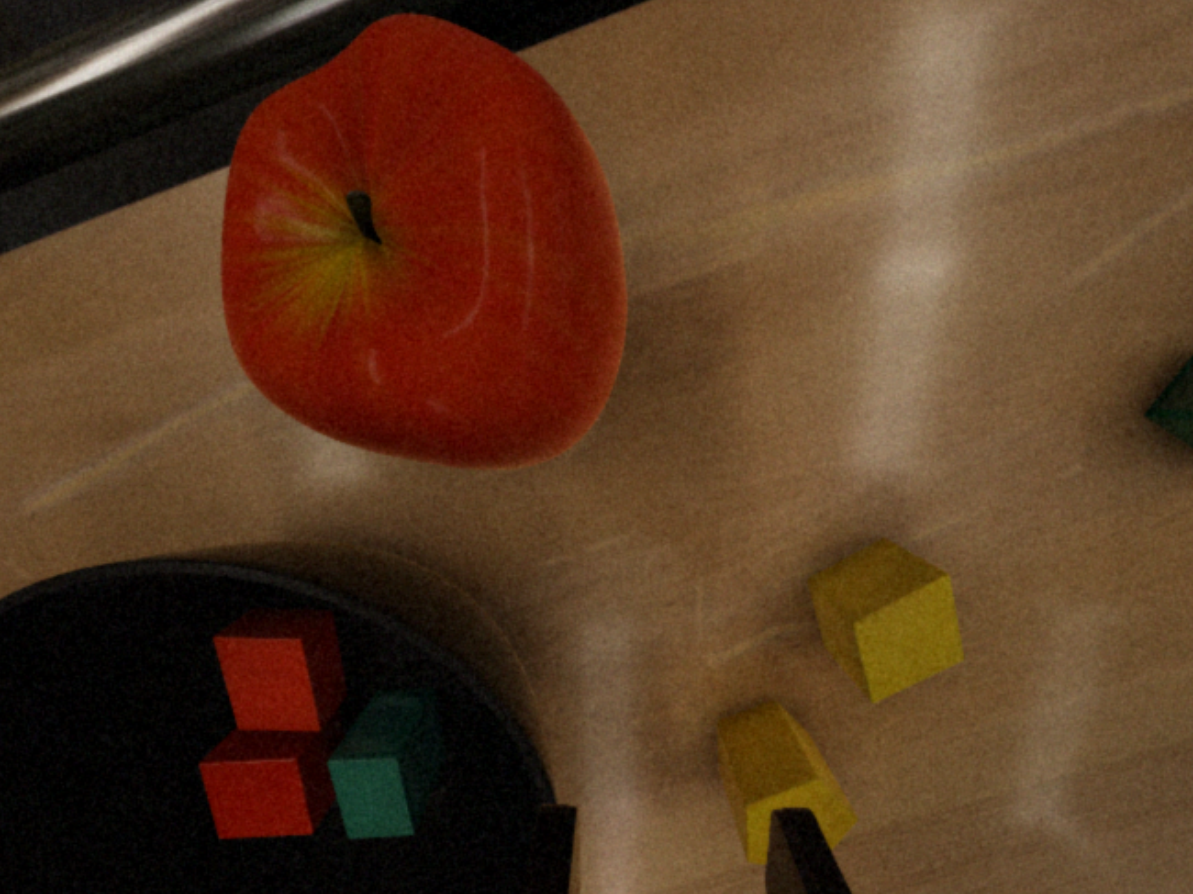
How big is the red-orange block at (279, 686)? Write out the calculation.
Physical size ≈ 4.2 cm
Opposite edges: (279, 607), (279, 730)
Size in pixels = 730 − 607 = 123 px
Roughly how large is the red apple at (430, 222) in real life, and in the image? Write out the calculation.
Physical size ≈ 6.6 cm
Opposite edges: (401, 458), (455, 24)
Size in pixels = √((455 − 401)² + (458 − 24)²) = 437 px
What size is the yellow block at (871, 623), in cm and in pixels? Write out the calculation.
Physical size ≈ 5.3 cm
Opposite edges: (824, 646), (952, 585)
Size in pixels = √((952 − 824)² + (646 − 585)²) = 142 px
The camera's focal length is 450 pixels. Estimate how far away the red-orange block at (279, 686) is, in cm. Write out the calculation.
Distance from the camera = focal length × physical size / size in pixels = 450 × 4.2 / 123 = 15.4 cm
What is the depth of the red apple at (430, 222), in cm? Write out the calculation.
Distance from the camera = focal length × physical size / size in pixels = 450 × 6.6 / 437 = 6.8 cm
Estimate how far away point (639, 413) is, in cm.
15.8
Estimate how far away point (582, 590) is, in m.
0.174
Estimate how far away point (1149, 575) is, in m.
0.180
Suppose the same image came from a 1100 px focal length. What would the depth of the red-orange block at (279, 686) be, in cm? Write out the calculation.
Distance from the camera = focal length × physical size / size in pixels = 1100 × 4.2 / 123 = 37.6 cm
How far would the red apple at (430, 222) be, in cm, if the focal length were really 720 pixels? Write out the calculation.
Distance from the camera = focal length × physical size / size in pixels = 720 × 6.6 / 437 = 10.9 cm
